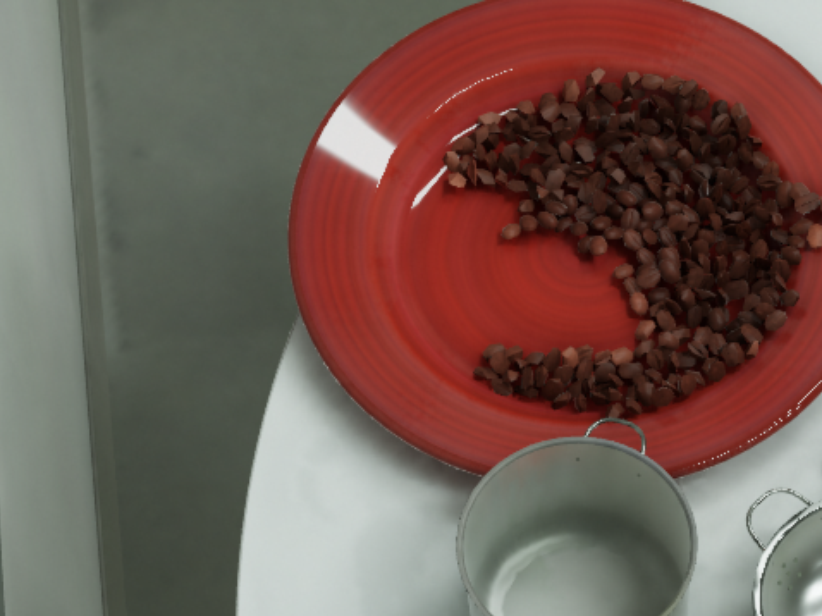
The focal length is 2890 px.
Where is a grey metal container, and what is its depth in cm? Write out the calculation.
Pixel: (616, 549)
Opposite edges: (469, 611), (696, 526)
Size in pixels = √((696 − 469)² + (611 − 526)²) = 242 px
Actual size ≈ 9.6 cm
Depth = focal length × actual size ÷ size in pixels = 2890 × 9.6 ÷ 242 = 114.6 cm
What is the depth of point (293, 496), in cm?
122.4
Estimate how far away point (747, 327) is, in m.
1.241
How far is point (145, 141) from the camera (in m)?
2.187
